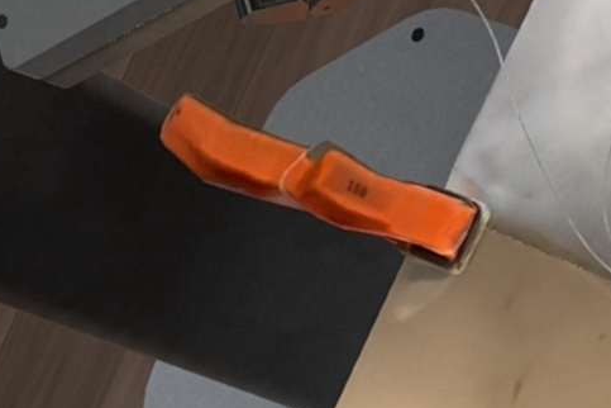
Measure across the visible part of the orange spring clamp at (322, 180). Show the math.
True size ~ 3.2 cm
Opposite edges: (311, 212), (336, 144)
Apparent size = sqrt((336 - 311)**2 + (212 - 144)**2) = 72 px
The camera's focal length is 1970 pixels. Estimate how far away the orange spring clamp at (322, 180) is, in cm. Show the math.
Distance from the camera = focal length * true size / apparent size = 1970 * 3.2 / 72 = 87.6 cm
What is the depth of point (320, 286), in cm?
127.0
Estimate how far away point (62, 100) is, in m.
1.057
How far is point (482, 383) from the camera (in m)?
0.814
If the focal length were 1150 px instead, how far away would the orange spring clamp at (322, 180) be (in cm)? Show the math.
Distance from the camera = focal length * true size / apparent size = 1150 * 3.2 / 72 = 51.1 cm
